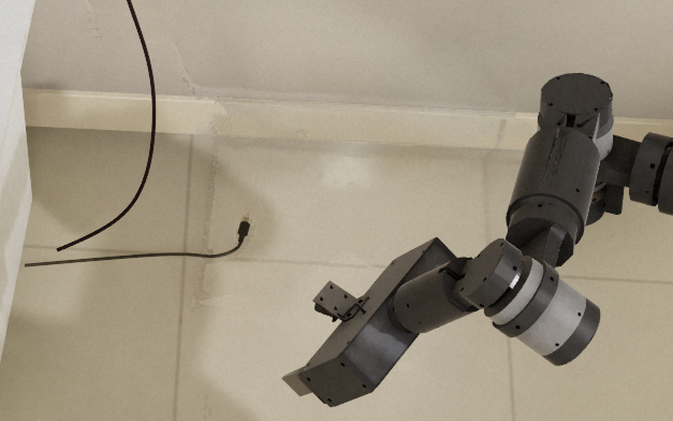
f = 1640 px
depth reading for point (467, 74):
7.5 feet
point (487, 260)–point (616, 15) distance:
3.2 feet
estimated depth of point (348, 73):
7.5 feet
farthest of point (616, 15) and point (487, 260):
point (616, 15)
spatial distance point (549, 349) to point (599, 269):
3.4 feet
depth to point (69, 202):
7.5 feet
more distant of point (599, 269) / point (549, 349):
point (599, 269)
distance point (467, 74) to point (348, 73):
0.5 feet
